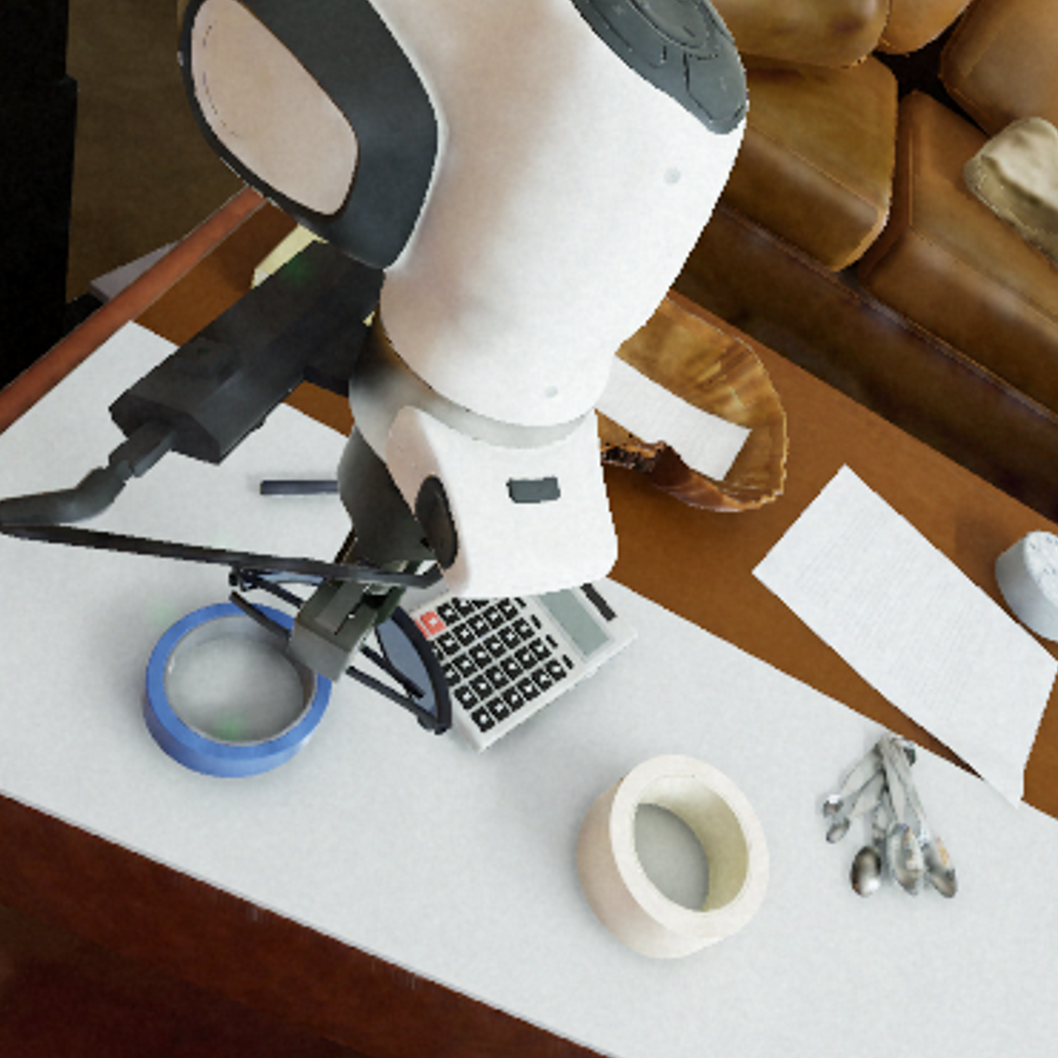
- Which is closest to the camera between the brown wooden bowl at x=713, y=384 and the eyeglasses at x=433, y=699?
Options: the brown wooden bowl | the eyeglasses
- the eyeglasses
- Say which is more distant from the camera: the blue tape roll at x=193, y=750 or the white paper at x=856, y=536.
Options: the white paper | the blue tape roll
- the white paper
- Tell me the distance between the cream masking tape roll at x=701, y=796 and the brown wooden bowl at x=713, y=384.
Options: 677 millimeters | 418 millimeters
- 418 millimeters
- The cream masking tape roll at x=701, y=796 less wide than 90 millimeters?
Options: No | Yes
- No
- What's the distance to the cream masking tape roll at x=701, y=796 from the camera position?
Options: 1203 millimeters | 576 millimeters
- 576 millimeters
